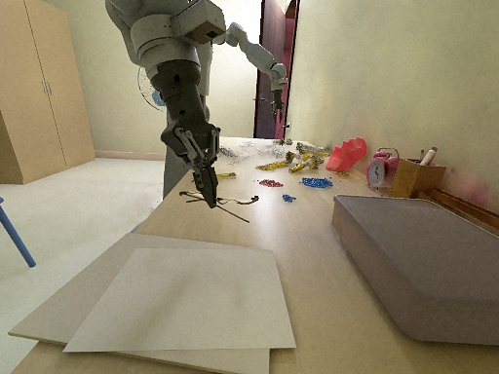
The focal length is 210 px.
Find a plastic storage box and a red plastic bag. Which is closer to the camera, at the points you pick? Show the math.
Plastic storage box: at (394, 293), depth: about 22.1 cm
Red plastic bag: at (339, 162), depth: about 76.9 cm
Compare the depths: 22.1 < 76.9
Answer: plastic storage box
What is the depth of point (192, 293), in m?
0.234
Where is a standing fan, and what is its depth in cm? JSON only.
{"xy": [154, 94], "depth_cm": 166.9}
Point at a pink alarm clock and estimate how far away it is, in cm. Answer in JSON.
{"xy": [388, 167], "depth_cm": 56.5}
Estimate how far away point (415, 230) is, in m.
0.289
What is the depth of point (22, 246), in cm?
118.0
